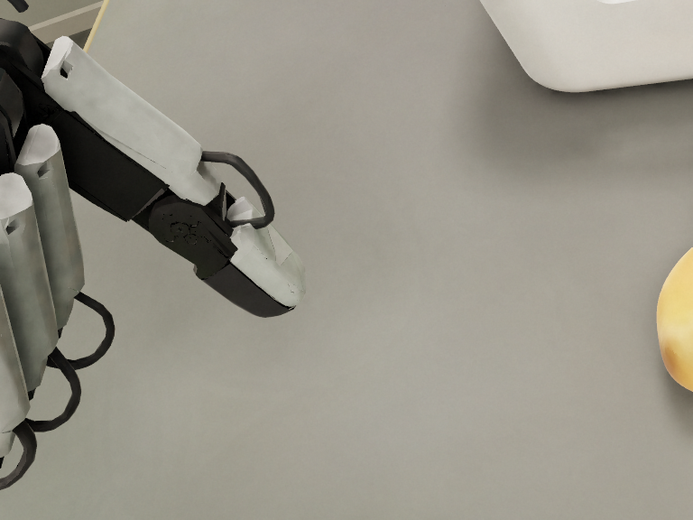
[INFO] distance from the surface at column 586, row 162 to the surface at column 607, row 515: 16.1 centimeters
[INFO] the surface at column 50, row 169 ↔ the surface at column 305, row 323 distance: 23.9 centimeters
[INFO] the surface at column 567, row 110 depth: 46.1 centimeters
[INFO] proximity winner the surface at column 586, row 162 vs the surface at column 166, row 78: the surface at column 586, row 162
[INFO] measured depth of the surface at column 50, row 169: 22.1 centimeters
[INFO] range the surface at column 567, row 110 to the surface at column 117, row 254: 24.5 centimeters
